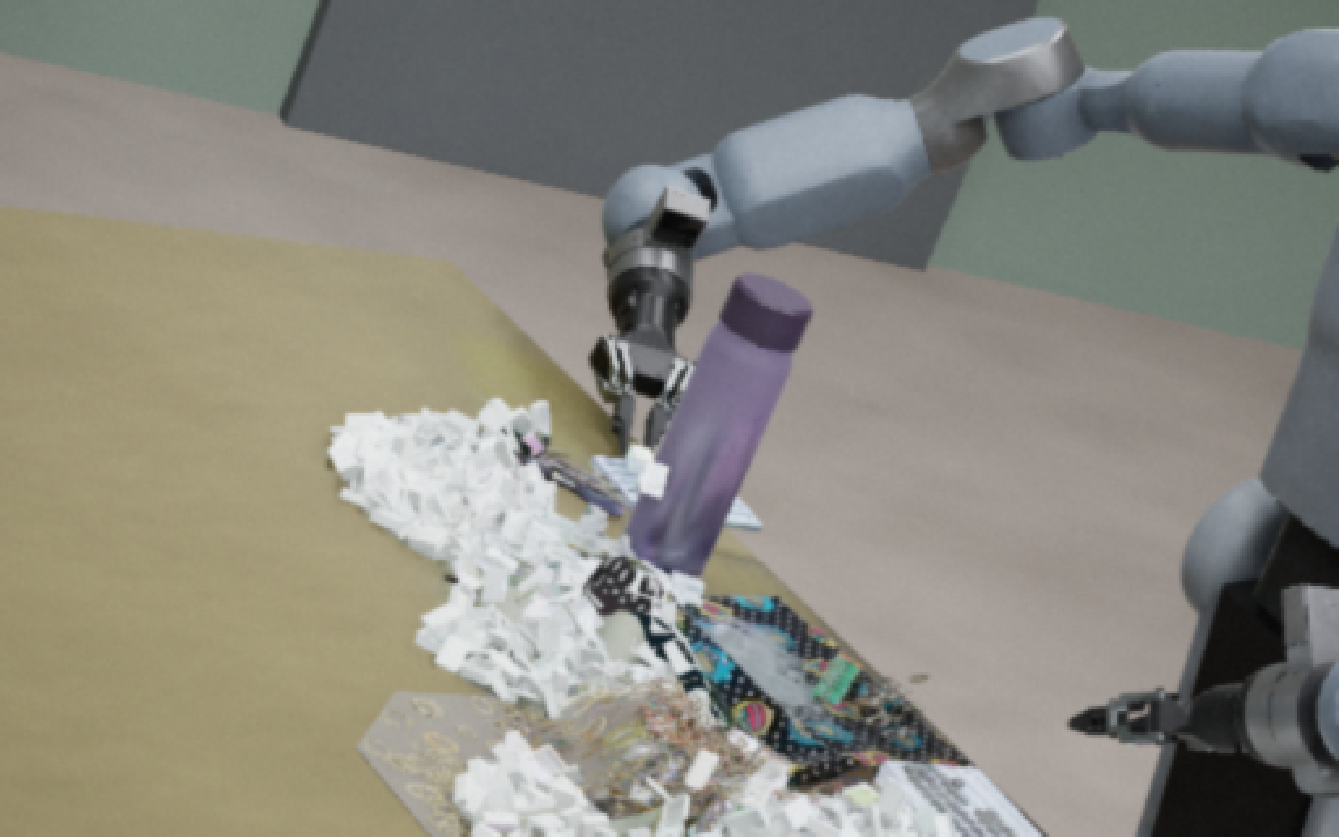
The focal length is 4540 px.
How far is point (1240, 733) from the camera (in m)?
3.223
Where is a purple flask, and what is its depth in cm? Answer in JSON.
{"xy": [728, 422], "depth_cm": 360.4}
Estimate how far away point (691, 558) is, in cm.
365.0
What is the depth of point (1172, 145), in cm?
389.8
